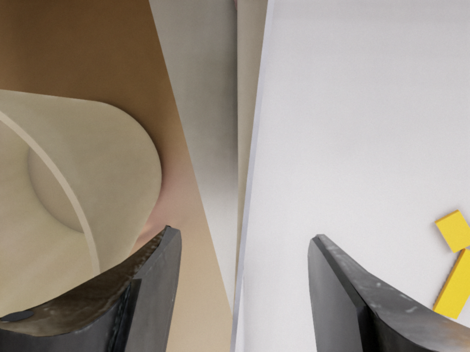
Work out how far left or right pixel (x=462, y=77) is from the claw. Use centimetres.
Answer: 8.2 centimeters to the right, more or less.
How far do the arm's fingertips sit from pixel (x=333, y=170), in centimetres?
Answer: Around 5.5 centimeters to pixel (x=333, y=170).
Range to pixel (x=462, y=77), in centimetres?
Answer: The camera is 16.3 centimeters from pixel (x=462, y=77).
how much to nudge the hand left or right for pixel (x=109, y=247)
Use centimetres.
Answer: Should be 12.6 centimeters to the left.
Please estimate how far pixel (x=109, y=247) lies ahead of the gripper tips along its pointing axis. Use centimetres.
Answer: Roughly 12.9 centimeters ahead of the tips.
